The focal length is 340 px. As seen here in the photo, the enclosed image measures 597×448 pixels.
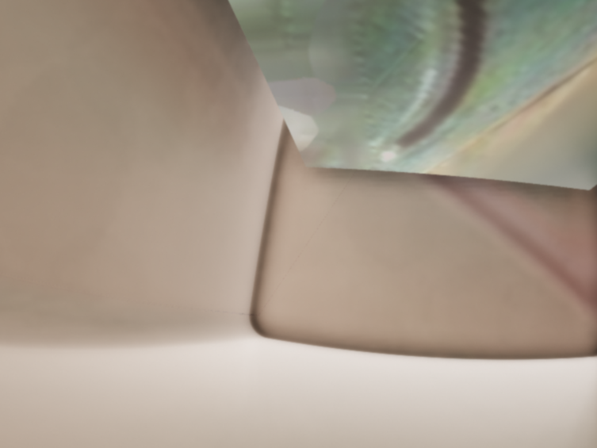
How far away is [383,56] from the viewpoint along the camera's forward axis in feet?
0.255

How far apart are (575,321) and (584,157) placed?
7.9 cm

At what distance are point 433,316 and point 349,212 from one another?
0.062 m

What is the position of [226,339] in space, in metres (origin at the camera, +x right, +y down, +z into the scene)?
(-0.025, 0.040, 0.113)

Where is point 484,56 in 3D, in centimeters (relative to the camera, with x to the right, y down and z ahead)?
(4.6, -4.1, 6.9)

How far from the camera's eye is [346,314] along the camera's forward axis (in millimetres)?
147

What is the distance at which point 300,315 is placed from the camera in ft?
0.497

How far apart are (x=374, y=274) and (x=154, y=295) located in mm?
97

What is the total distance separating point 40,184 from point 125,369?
3.5 cm

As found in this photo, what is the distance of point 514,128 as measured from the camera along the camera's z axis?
9.3cm

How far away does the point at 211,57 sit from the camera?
100 millimetres

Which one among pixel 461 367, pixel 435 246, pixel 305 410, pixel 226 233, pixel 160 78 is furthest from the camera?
pixel 435 246

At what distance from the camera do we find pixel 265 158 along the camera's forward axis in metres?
0.159

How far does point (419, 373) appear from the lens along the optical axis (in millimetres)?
85

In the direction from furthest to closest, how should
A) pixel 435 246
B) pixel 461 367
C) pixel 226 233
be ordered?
pixel 435 246 > pixel 226 233 > pixel 461 367

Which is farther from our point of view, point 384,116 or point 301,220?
point 301,220

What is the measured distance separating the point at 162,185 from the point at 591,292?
7.34 inches

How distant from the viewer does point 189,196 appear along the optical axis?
0.099 meters

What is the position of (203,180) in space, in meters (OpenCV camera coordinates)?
(-0.030, -0.014, 0.106)

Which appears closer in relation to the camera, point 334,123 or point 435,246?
point 334,123

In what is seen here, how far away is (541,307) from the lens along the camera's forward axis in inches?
5.00

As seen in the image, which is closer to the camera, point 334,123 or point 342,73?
point 342,73

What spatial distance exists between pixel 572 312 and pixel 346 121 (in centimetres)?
13.7
